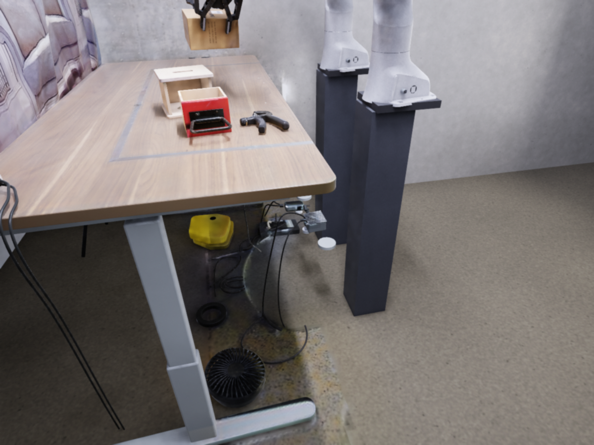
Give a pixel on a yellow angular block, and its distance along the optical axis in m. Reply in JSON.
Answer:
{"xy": [209, 227], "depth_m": 2.054}

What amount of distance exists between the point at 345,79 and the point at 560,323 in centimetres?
132.7

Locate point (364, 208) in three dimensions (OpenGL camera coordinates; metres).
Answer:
(0.231, 0.049, -1.308)

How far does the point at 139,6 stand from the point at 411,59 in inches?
56.44

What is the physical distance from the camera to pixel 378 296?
156.5 cm

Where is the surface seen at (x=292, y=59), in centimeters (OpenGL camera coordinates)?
(-2.3, 86.9, -202.2)

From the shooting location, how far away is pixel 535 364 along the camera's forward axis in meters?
1.39

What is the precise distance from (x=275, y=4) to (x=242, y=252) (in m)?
1.25

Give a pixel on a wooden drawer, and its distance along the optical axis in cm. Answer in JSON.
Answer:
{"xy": [210, 104], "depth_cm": 94.4}

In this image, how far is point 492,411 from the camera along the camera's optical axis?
4.085ft

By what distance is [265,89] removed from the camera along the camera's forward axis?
4.493 ft

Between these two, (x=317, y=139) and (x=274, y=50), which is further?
(x=274, y=50)

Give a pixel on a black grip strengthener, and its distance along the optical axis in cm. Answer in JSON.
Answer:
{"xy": [261, 120], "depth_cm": 100.4}

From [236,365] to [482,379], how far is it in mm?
868

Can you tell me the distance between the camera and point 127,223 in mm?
727

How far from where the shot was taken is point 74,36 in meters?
1.49

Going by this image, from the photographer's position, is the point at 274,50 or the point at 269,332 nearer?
the point at 269,332

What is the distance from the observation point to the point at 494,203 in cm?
235.9

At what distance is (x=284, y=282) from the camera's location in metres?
1.79

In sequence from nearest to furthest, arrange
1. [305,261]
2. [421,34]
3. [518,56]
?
[305,261] → [421,34] → [518,56]

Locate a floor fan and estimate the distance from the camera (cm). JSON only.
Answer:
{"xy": [245, 384], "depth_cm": 125.0}
